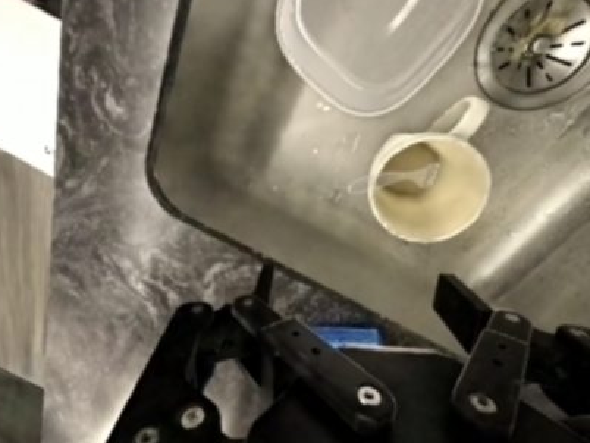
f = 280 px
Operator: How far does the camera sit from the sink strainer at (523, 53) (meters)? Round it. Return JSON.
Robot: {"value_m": 0.30}
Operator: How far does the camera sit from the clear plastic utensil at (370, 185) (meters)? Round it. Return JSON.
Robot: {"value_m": 0.23}
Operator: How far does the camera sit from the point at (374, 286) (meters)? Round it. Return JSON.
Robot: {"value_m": 0.31}
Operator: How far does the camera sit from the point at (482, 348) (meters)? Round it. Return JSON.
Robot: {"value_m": 0.09}
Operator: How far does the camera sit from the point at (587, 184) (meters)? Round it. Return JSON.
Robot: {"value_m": 0.30}
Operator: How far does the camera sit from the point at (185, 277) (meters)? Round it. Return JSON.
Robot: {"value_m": 0.28}
